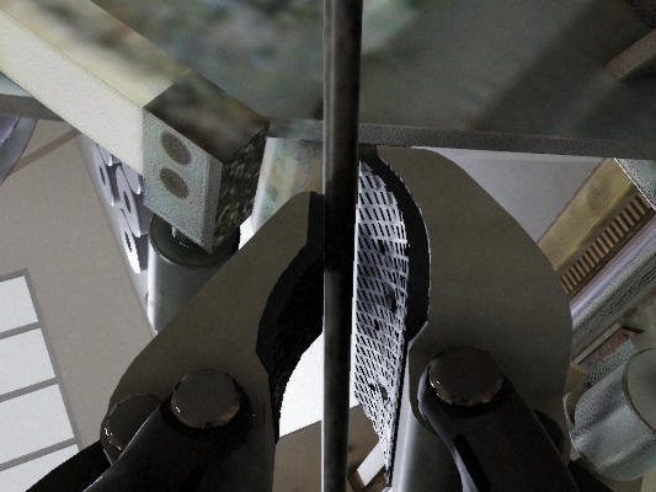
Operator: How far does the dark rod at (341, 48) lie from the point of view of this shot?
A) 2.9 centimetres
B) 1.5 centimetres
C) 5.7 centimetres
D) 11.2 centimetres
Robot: D
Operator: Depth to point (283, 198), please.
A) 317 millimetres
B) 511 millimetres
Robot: A
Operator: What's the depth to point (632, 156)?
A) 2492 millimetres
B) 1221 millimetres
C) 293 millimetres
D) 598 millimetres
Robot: C
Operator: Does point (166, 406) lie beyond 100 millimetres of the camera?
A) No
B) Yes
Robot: A
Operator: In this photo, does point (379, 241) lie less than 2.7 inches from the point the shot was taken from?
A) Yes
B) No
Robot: B
